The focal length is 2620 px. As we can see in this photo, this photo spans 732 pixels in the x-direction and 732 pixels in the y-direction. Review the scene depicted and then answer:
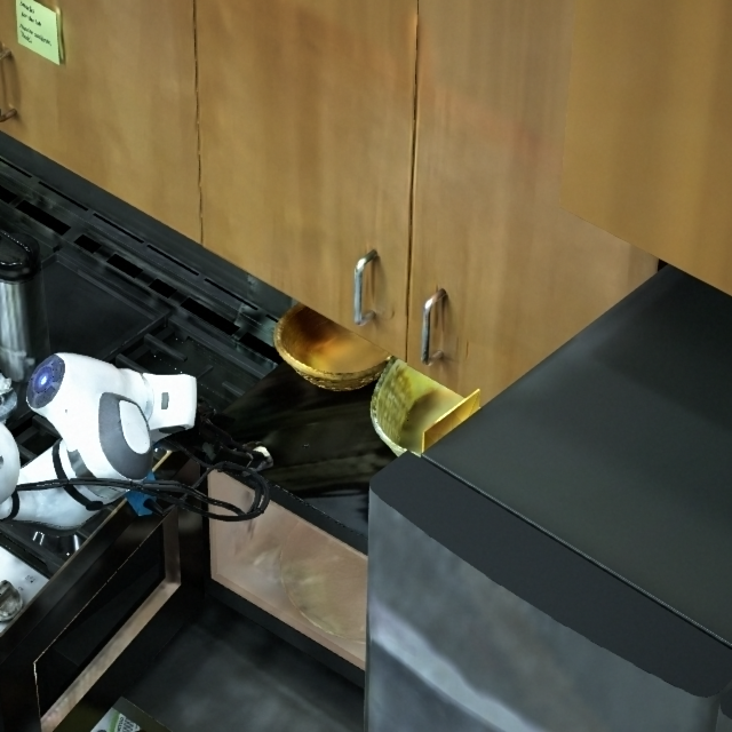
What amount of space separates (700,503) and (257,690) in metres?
1.118

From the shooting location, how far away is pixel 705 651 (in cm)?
236.2

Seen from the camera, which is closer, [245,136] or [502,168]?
[502,168]

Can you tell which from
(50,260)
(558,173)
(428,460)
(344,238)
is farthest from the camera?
(50,260)

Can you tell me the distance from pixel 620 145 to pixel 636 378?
0.958ft

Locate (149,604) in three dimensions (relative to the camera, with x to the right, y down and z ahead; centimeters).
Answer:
(-28.8, 31.6, 347.5)

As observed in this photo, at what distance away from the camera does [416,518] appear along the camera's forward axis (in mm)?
2483

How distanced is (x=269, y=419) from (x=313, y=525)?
0.566 feet

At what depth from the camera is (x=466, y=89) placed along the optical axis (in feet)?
9.513

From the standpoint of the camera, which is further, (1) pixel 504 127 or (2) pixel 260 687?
(2) pixel 260 687

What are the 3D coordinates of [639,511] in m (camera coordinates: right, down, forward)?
(0.264, 0.140, 2.523)

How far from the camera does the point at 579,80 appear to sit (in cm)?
247.2

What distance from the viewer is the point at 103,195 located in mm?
4031

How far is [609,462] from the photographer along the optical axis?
8.446 ft

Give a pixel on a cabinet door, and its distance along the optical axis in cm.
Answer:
(272, 209), 325.7 cm

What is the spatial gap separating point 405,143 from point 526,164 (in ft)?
0.601

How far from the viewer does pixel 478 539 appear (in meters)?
2.464

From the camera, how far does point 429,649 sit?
2563mm
